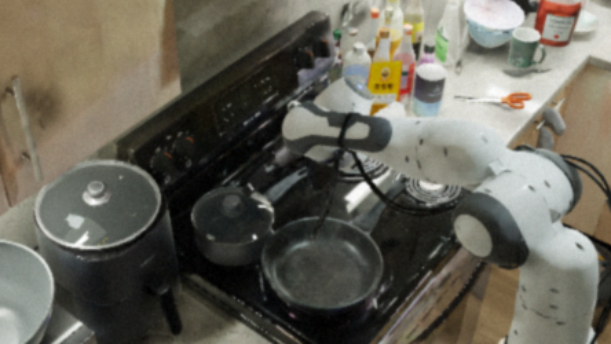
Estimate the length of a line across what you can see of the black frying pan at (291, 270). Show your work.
Real span ≈ 26.3 cm
Edges: (267, 279), (379, 251)
Apparent span = sqrt((379 - 267)^2 + (279 - 251)^2) = 115 px
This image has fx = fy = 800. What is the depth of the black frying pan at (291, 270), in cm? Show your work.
Depth = focal length * real span / apparent span = 800 * 26.3 / 115 = 183.0 cm
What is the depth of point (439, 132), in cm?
124.7
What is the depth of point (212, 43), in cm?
204.4
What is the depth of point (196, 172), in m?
2.009
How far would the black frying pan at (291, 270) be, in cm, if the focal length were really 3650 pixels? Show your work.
Depth = focal length * real span / apparent span = 3650 * 26.3 / 115 = 834.7 cm
